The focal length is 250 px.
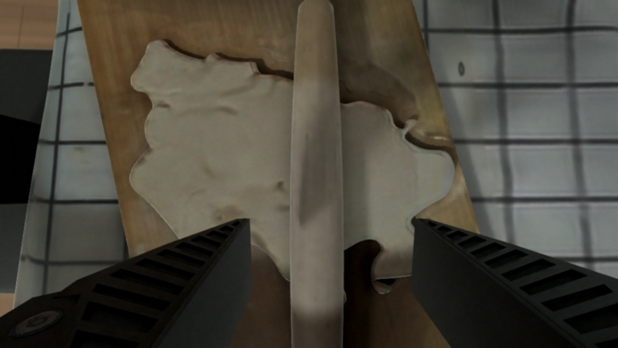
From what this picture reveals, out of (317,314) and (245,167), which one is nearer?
(317,314)

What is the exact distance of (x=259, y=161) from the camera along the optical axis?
0.14 metres

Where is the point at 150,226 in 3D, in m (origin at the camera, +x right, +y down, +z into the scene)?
(-0.089, 0.029, 0.139)

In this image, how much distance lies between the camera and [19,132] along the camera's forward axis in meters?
0.42

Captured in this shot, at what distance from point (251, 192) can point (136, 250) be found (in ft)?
0.24

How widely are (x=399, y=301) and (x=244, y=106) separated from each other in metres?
0.14

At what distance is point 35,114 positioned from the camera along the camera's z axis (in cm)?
57.9

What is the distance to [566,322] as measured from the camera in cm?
3.9

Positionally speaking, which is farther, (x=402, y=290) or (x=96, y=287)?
(x=402, y=290)

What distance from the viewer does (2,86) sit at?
22.94 inches

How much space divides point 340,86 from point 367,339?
14.4cm

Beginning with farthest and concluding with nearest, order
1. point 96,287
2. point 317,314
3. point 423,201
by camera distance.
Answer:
1. point 423,201
2. point 317,314
3. point 96,287

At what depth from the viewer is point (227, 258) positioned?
0.207 ft

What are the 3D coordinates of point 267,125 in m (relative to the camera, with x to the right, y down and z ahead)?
(-0.023, -0.027, 0.137)

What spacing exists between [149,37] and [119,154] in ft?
0.23

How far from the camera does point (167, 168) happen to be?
5.38 inches

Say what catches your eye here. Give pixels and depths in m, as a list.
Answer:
- wooden rolling pin [314, 103]: 0.113 m

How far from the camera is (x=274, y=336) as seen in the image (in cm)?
13.6
